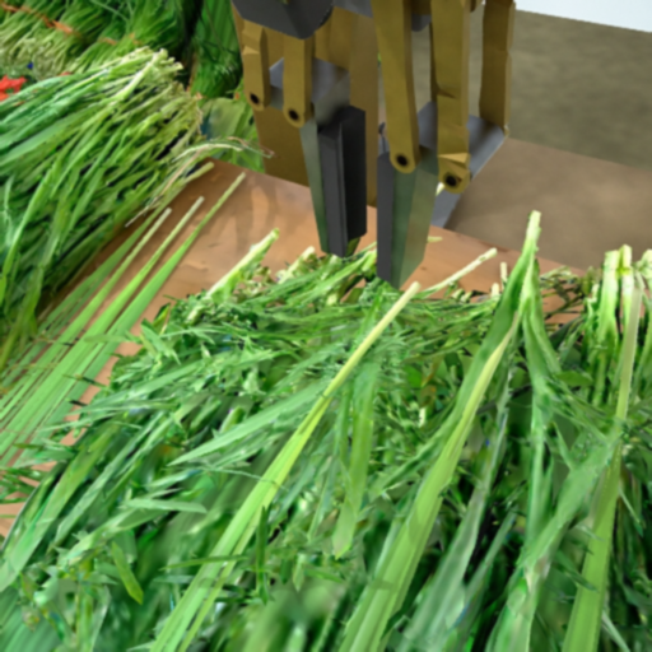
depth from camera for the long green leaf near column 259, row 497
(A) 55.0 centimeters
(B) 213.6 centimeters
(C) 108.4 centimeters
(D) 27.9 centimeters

(D) 27.9 centimeters

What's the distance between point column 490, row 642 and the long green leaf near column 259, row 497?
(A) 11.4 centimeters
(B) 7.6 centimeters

(A) 11.4 centimeters

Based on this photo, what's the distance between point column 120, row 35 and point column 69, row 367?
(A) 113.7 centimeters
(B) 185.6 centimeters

(A) 113.7 centimeters

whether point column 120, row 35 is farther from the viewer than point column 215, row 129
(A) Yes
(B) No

(A) Yes

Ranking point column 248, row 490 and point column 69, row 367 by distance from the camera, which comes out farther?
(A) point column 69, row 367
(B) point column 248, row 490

(A) point column 69, row 367

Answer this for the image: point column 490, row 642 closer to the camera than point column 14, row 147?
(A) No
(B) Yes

(B) Yes

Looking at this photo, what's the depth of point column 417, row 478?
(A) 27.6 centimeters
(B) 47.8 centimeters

(A) 27.6 centimeters

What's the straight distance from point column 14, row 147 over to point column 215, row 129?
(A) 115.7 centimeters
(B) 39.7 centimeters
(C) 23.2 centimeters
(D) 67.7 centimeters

(D) 67.7 centimeters

